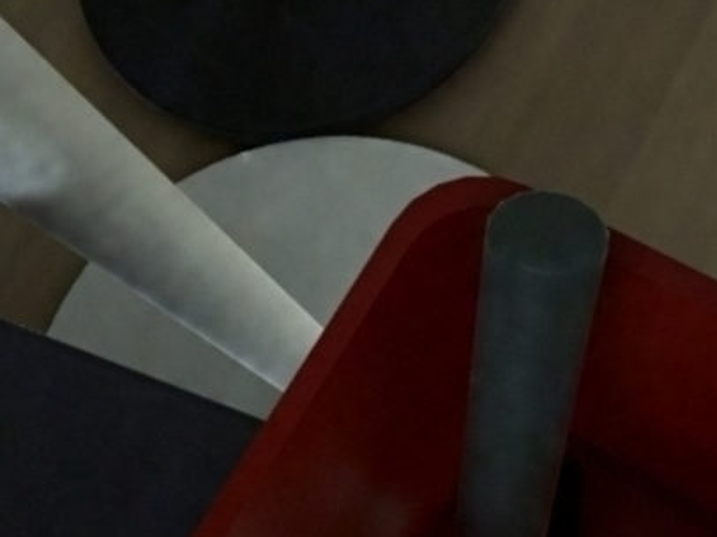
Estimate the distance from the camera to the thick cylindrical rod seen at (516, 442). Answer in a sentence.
In this image, the depth of the thick cylindrical rod seen at (516, 442) is roughly 16.2 cm.
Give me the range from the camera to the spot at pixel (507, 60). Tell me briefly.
The spot at pixel (507, 60) sits 72.1 cm from the camera.
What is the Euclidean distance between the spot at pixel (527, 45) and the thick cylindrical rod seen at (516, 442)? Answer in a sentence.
From the spot at pixel (527, 45) to the thick cylindrical rod seen at (516, 442) it is 59.2 cm.
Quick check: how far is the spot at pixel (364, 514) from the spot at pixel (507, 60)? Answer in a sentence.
The real-world distance between the spot at pixel (364, 514) and the spot at pixel (507, 60) is approximately 56.6 cm.
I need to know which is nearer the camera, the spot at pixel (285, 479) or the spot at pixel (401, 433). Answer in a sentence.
Looking at the spot at pixel (285, 479) and the spot at pixel (401, 433), what sits nearer the lens is the spot at pixel (285, 479).
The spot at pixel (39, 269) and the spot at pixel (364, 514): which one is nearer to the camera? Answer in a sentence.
Looking at the spot at pixel (39, 269) and the spot at pixel (364, 514), the camera sits closer to the spot at pixel (364, 514).
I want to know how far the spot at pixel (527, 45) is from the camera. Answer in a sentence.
The spot at pixel (527, 45) lies at roughly 72.2 cm from the camera.
